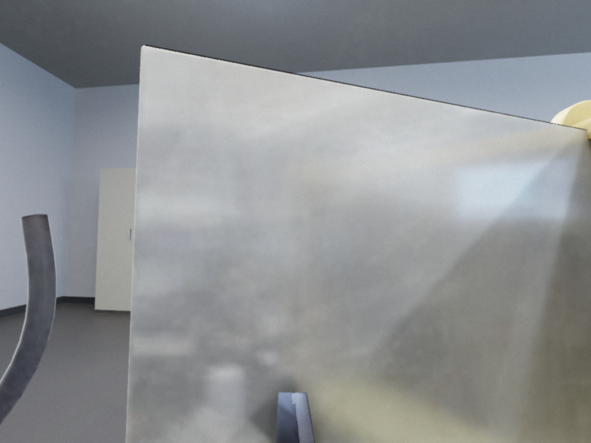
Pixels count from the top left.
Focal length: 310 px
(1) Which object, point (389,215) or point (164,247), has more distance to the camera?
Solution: point (389,215)
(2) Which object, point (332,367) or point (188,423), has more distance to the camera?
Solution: point (332,367)
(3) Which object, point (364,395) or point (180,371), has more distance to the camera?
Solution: point (364,395)
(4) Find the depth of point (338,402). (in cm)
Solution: around 12.6 cm
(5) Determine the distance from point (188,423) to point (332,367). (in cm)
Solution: around 5.7 cm
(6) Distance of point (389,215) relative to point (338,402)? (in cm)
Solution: around 8.1 cm
